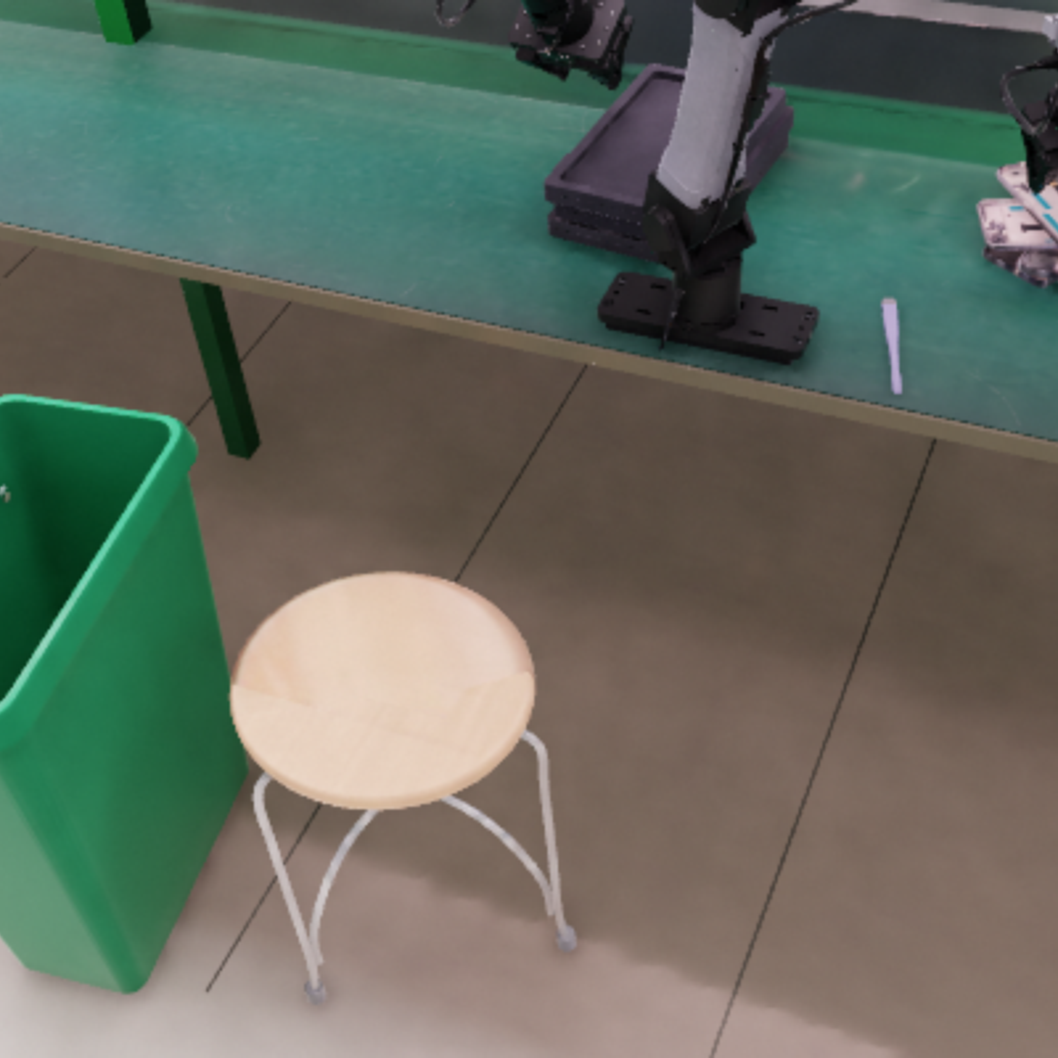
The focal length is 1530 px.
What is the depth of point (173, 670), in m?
1.737
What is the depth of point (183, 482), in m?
1.669
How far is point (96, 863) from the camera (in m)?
1.638
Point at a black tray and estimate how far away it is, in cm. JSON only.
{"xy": [559, 231], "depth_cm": 156.6}
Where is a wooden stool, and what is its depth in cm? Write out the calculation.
Position in the image: (337, 731)
Edges: (253, 807), (544, 745)
Span in the image = √((544 − 253)² + (807 − 745)²) = 298 px
Physical span ≈ 29.9 cm
Depth = focal length × physical span ÷ span in the image = 1530 × 29.9 ÷ 298 = 153.5 cm
